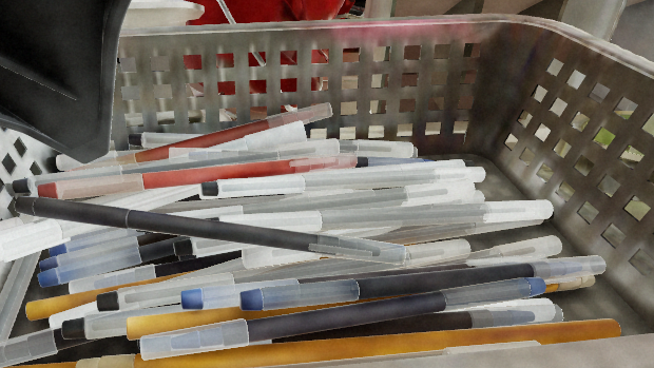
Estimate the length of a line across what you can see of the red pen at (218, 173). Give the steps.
Physical size ≈ 14.1 cm
Opposite edges: (38, 192), (357, 159)
Apparent size = √((357 − 38)² + (192 − 159)²) = 321 px
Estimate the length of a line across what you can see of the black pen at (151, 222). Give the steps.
Physical size ≈ 14.1 cm
Opposite edges: (14, 205), (405, 255)
Apparent size = √((405 − 14)² + (255 − 205)²) = 394 px
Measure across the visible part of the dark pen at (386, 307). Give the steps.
Physical size ≈ 14.0 cm
Opposite edges: (140, 349), (544, 281)
Apparent size = √((544 − 140)² + (349 − 281)²) = 410 px
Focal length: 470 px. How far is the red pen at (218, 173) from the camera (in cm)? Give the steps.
Depth = focal length × physical size / apparent size = 470 × 14.1 / 321 = 20.6 cm
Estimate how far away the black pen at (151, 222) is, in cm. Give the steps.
Depth = focal length × physical size / apparent size = 470 × 14.1 / 394 = 16.8 cm
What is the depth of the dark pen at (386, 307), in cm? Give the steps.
Depth = focal length × physical size / apparent size = 470 × 14.0 / 410 = 16.0 cm
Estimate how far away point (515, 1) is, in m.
0.292
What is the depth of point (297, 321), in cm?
15.2
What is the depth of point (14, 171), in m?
0.218
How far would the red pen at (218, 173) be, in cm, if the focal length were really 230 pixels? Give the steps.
Depth = focal length × physical size / apparent size = 230 × 14.1 / 321 = 10.1 cm
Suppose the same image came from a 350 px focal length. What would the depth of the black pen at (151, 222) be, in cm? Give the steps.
Depth = focal length × physical size / apparent size = 350 × 14.1 / 394 = 12.5 cm
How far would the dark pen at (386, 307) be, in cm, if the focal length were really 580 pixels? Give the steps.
Depth = focal length × physical size / apparent size = 580 × 14.0 / 410 = 19.8 cm
